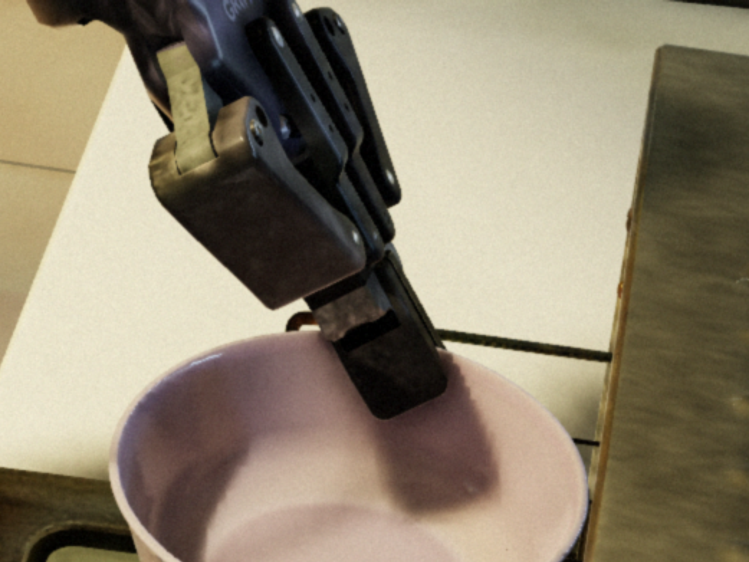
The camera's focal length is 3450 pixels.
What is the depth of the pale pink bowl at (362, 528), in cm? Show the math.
Real size ≈ 11.2 cm
Edges: (110, 482), (574, 545)
Size in pixels = √((574 − 110)² + (545 − 482)²) = 468 px
Distance from the camera = focal length × real size / size in pixels = 3450 × 11.2 / 468 = 82.6 cm
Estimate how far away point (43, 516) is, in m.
1.056
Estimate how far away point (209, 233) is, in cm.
82.5
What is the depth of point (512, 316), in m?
1.283
